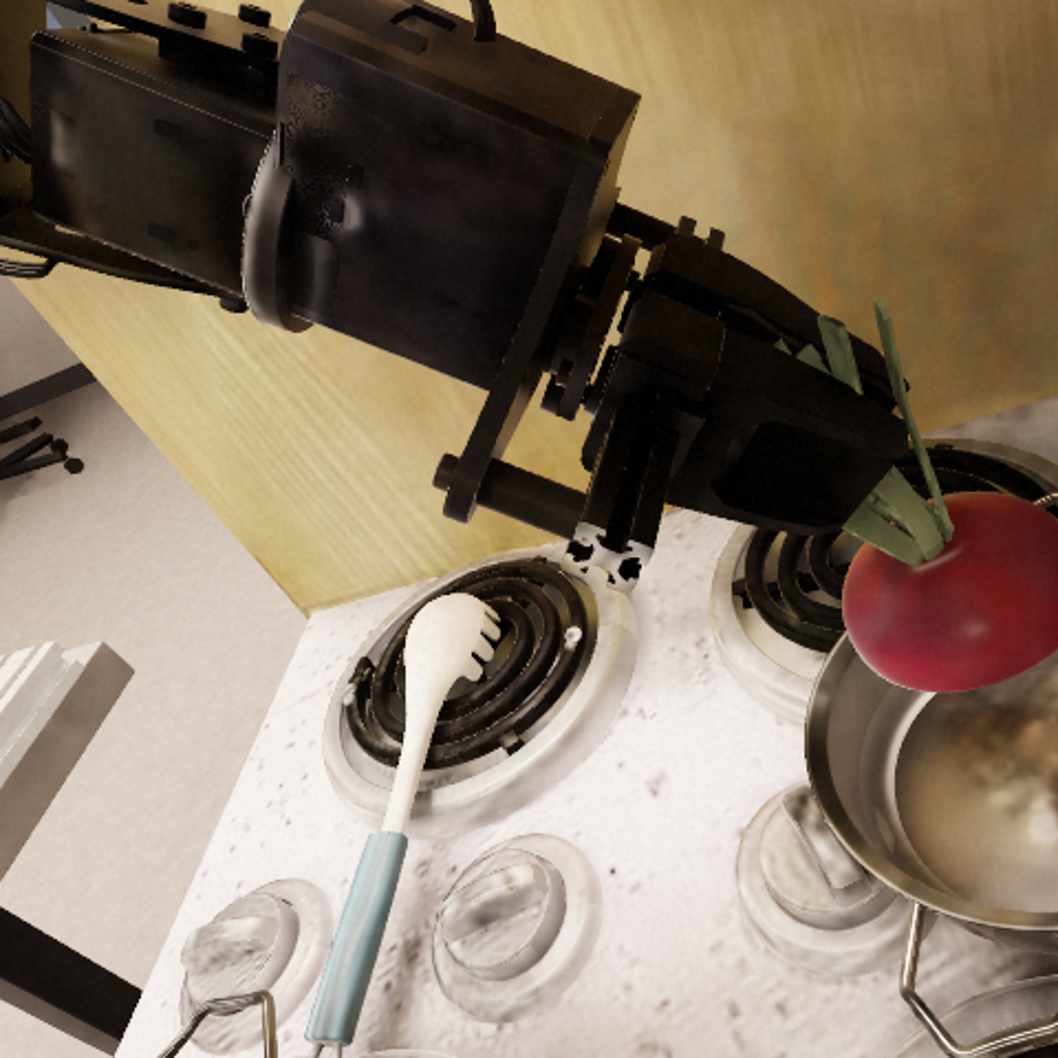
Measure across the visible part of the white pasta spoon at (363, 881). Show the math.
Actual span ≈ 14.7 cm
Edges: (306, 1040), (468, 595)
Apparent span = sqrt((468 - 306)^2 + (1040 - 595)^2) = 474 px
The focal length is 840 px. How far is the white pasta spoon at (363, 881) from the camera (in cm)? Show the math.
Depth = focal length * actual span / apparent span = 840 * 14.7 / 474 = 26.1 cm
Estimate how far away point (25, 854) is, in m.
1.39
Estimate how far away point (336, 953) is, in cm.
23.8
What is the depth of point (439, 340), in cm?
13.6
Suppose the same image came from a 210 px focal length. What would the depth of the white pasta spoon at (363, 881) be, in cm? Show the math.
Depth = focal length * actual span / apparent span = 210 * 14.7 / 474 = 6.5 cm
